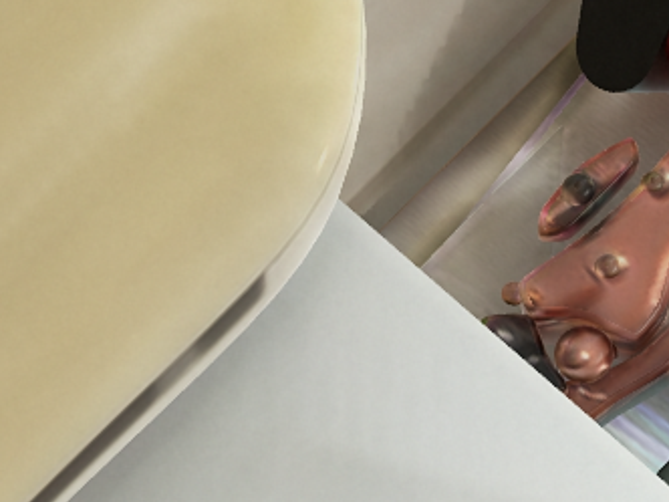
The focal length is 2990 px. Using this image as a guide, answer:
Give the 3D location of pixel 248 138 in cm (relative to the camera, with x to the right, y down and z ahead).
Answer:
(-1.4, -1.8, 48.7)

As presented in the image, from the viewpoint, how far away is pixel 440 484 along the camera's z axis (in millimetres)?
545

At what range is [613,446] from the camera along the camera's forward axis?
54.5cm

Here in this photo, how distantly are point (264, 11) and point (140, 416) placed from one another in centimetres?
7.7

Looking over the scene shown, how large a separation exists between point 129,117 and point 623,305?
0.330 m

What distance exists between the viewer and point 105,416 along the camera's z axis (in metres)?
0.503

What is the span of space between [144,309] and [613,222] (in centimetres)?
32.3

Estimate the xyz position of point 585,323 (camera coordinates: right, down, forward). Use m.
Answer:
(0.066, 0.019, 0.788)

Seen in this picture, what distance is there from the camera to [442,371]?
55.5cm

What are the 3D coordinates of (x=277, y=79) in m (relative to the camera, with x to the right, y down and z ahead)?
(-0.009, -0.028, 0.489)

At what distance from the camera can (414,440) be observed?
550mm

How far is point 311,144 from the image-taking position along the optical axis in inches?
19.82

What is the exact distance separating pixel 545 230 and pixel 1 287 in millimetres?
350

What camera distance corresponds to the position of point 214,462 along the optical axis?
1.811 feet

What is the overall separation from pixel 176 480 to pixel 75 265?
88 millimetres

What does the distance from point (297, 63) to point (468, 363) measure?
8.6 centimetres

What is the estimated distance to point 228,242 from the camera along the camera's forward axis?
49.6cm

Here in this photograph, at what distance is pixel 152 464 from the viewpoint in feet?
1.815
